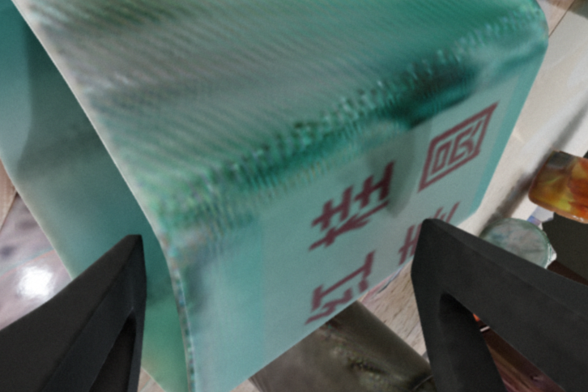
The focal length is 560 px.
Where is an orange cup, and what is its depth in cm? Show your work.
Position in the image: (560, 179)
Endpoints: (561, 215), (581, 157)
Size in pixels = √((581 - 561)² + (215 - 157)²) = 61 px
Physical size ≈ 5.9 cm
Distance = focal length · physical size / size in pixels = 560 · 5.9 / 61 = 54.2 cm
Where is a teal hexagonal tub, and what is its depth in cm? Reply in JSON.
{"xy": [356, 15], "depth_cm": 9.5}
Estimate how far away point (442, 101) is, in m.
0.098
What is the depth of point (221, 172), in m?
0.078
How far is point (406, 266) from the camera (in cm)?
47.4
